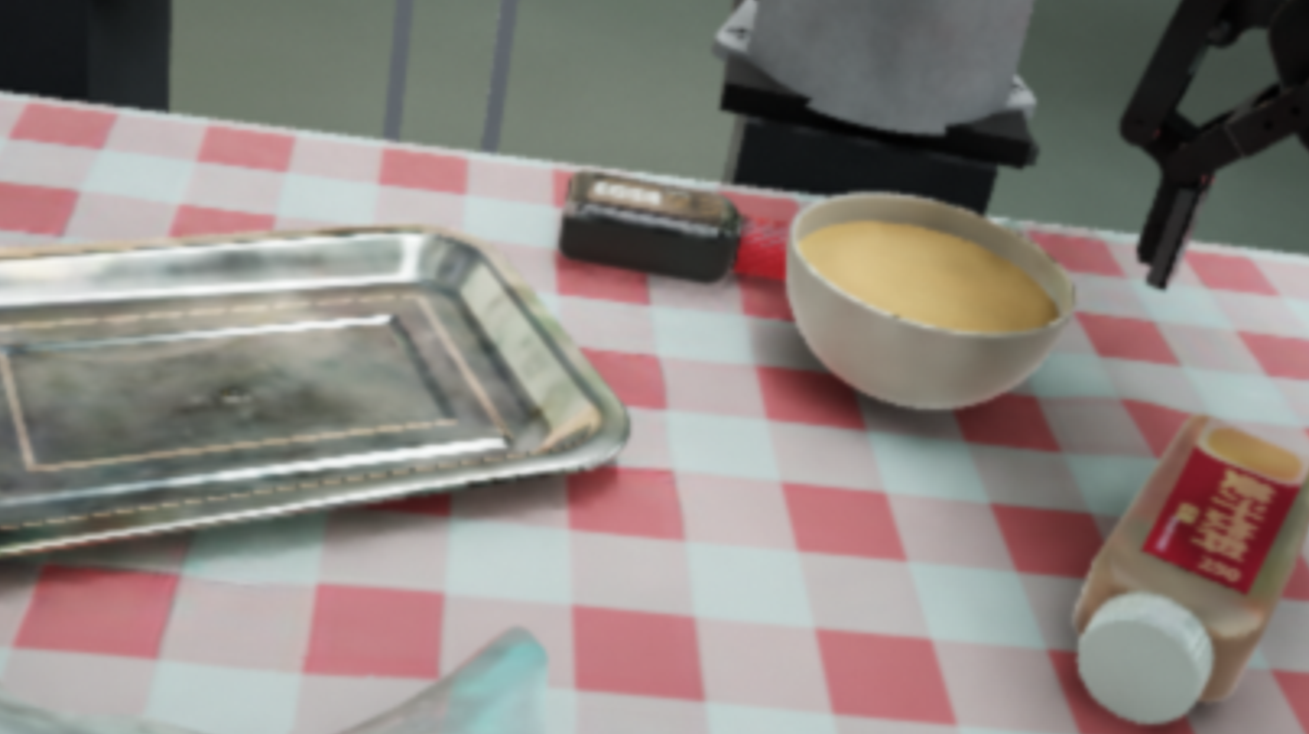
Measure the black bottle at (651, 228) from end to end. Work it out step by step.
Actual size ≈ 7.8 cm
Edges: (562, 212), (740, 244)
Size in the image = √((740 - 562)² + (244 - 212)²) = 181 px
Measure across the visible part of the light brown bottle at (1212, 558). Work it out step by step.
Actual size ≈ 5.6 cm
Edges: (1124, 514), (1282, 593)
Size in the image = √((1282 - 1124)² + (593 - 514)²) = 177 px
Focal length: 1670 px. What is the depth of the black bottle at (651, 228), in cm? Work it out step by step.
Depth = focal length · actual size / size in the image = 1670 · 7.8 / 181 = 72.0 cm
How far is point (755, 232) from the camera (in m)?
0.732
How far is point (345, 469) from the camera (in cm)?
57.2
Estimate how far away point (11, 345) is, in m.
0.598
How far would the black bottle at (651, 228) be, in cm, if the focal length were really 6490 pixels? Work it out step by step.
Depth = focal length · actual size / size in the image = 6490 · 7.8 / 181 = 279.7 cm
